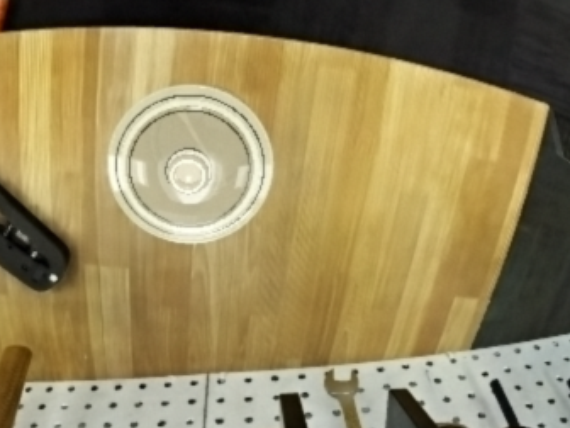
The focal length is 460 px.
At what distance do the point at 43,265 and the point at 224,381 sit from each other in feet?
0.66

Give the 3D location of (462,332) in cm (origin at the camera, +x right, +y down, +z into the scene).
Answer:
(17.9, 11.1, 42.6)

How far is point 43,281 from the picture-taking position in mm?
355

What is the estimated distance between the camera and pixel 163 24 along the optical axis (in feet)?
3.20

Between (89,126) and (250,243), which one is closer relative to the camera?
(89,126)

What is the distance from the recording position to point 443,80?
1.126ft

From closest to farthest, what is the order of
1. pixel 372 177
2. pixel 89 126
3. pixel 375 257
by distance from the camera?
pixel 89 126 < pixel 372 177 < pixel 375 257

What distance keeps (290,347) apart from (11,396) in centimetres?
25.1

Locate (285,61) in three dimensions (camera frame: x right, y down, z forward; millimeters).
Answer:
(2, -113, 330)

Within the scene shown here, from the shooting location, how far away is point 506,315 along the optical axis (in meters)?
1.33

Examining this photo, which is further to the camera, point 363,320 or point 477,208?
point 363,320

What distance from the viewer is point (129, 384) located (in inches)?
15.75

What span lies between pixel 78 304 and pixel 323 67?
11.36 inches

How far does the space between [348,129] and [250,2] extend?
765 millimetres

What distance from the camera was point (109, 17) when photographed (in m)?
0.95

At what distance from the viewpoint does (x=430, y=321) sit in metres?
0.42

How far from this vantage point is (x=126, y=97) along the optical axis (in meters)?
0.33
